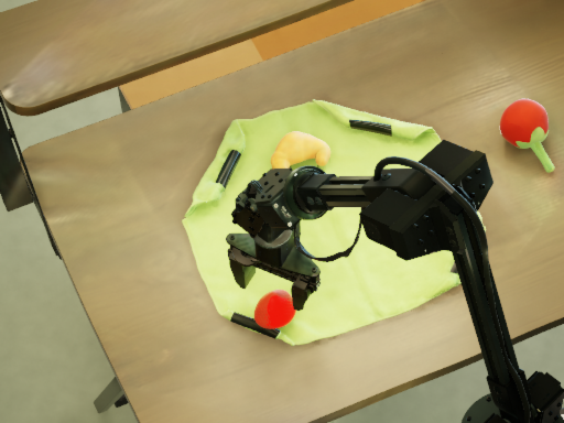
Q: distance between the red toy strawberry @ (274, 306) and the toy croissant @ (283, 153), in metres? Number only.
0.21
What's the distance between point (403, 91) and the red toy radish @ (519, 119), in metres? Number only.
0.15
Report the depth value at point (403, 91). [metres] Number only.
2.15
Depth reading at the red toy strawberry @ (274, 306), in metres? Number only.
1.95
